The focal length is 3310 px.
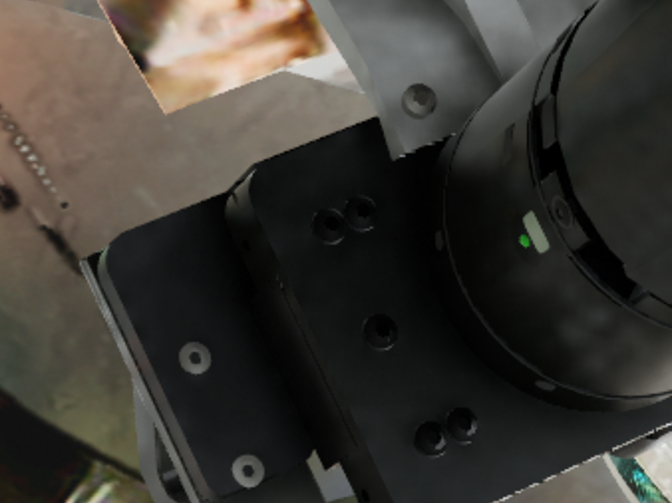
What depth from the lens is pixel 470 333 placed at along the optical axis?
0.530 metres

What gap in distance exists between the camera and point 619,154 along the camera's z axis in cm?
46.8

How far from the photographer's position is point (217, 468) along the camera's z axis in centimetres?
53.5

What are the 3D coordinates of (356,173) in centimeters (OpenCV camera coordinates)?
(0.3, -1.3, 53.6)

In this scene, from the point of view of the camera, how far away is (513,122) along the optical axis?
50.4cm

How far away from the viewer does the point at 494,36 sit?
1.786ft

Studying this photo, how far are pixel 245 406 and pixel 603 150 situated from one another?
0.095 m

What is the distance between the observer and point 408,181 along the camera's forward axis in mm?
539

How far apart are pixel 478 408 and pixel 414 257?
0.087ft

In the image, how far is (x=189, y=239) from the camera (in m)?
0.545

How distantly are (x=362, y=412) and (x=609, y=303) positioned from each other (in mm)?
51

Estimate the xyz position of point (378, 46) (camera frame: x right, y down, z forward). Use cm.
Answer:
(0.7, -3.3, 54.2)

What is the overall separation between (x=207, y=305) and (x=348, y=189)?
1.22 inches

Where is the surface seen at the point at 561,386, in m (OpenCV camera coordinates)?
(0.036, 0.022, 0.527)

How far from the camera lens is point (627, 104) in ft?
1.520

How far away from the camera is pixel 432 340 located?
532 millimetres

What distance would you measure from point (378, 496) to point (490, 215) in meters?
0.050
